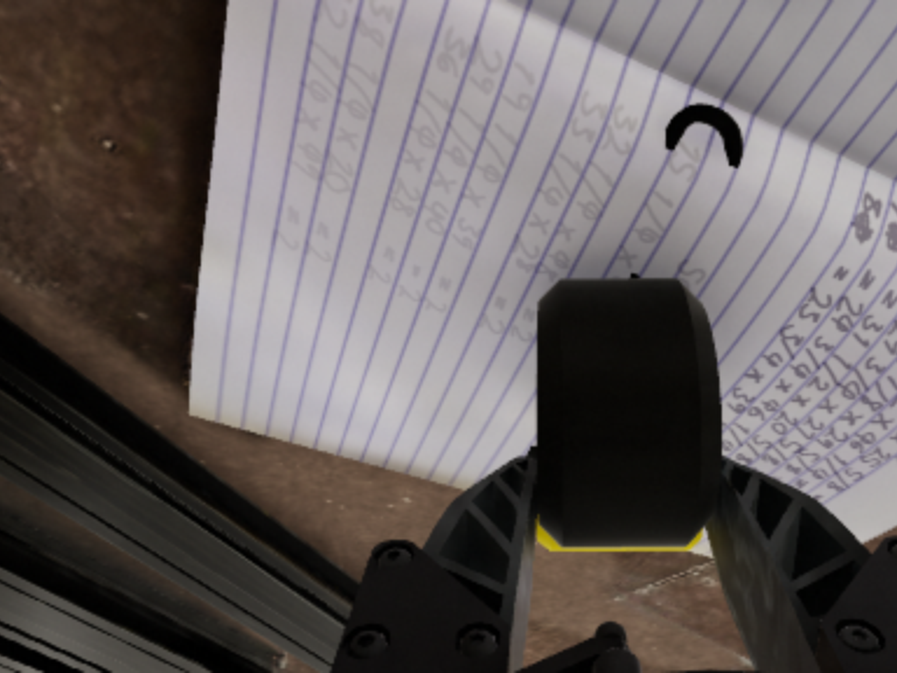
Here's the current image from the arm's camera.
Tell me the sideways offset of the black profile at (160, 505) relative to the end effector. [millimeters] left 142
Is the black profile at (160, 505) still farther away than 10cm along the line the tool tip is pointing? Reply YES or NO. NO
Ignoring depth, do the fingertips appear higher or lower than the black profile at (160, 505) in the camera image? higher
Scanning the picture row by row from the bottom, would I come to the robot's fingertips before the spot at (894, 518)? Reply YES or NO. NO
